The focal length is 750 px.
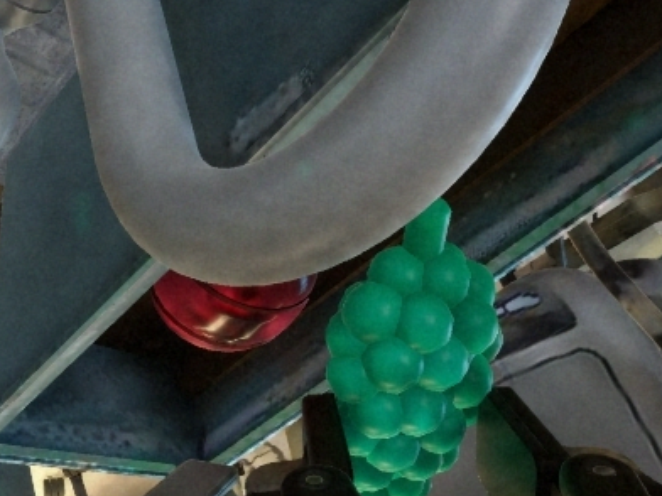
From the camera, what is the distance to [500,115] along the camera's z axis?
0.324ft

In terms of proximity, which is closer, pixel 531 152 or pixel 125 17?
pixel 125 17

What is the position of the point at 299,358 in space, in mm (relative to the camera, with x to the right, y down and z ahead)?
(-11, 38, 256)

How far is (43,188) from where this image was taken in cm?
24.5

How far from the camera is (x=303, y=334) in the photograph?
0.846ft

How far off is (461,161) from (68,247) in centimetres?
14.8

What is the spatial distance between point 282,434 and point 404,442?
1.94 meters

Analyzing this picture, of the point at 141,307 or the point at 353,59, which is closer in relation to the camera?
the point at 353,59

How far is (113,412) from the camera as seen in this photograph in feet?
0.84

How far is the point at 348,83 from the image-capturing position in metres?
0.15

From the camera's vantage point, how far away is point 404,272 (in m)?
0.15

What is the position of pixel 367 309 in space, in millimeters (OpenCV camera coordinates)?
(7, 12, 148)

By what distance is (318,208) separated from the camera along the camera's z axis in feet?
0.33

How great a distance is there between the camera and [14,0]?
223mm

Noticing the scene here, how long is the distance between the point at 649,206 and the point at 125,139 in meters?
0.89

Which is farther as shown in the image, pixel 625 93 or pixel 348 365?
pixel 625 93

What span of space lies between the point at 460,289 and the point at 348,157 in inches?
2.46
